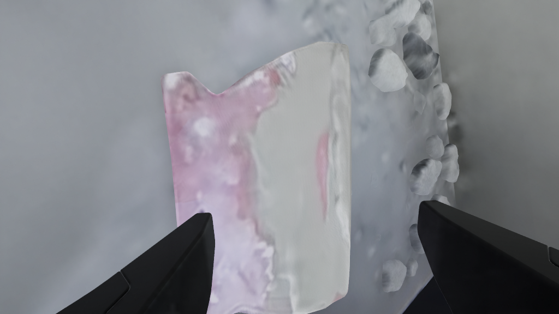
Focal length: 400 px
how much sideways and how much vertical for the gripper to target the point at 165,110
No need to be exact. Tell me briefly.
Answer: Translate 6 centimetres to the left and 1 centimetre up.
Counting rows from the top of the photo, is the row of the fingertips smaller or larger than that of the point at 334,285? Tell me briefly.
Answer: The row number is smaller for the fingertips.
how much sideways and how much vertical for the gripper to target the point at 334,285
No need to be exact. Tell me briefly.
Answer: Translate 3 centimetres to the right and 12 centimetres down.
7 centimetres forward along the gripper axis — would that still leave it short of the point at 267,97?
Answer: yes
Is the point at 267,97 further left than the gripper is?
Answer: yes
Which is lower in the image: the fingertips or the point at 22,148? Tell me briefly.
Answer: The fingertips are lower in the image.
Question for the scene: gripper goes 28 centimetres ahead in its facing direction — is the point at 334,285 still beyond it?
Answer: no
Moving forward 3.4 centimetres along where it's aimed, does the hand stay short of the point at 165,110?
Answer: yes
